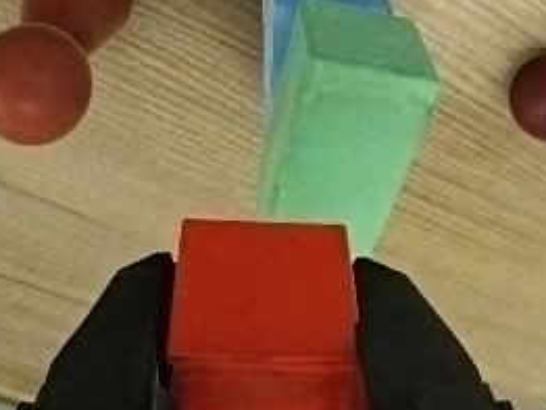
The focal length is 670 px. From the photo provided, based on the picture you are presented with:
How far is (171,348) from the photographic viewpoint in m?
0.098

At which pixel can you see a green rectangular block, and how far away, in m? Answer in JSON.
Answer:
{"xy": [371, 125], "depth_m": 0.139}

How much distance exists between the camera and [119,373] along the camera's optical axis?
91 mm

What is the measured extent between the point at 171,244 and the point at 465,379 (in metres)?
0.206

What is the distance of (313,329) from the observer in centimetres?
10.3

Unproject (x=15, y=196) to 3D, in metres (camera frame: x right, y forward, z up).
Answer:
(-0.106, 0.265, 0.002)

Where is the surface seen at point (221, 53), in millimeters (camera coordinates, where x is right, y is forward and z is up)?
(-17, 223, 52)

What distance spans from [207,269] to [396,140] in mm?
55

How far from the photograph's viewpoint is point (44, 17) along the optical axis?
17.2 cm

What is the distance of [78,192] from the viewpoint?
0.865ft

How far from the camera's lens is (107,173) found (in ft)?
0.844

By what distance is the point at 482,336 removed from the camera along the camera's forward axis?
0.341 metres

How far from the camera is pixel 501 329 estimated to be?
33.8 cm
